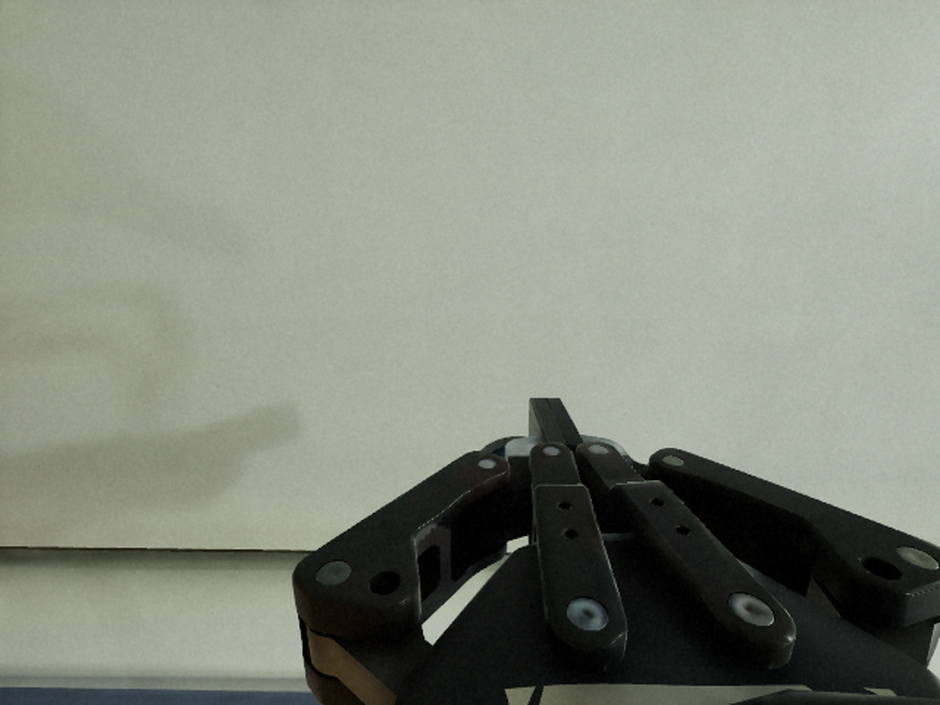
Q: Which way should you move, and how far in each direction, so you point directly at pixel (461, 154) (inches)?
A: Left 1 in and up 4 in
Q: Quick one: is pixel (266, 486) leftward of the tool tip? Answer yes or no.
A: Yes
Q: left or right of the gripper, pixel (334, 105)?
A: Left
Q: How far must the jaws travel forward to reach the level of pixel (266, 486) (inches)?
A: 4 in
Q: Is moving up or moving down in the wrist cam view what aims the gripper at pixel (334, 105)?
A: Up
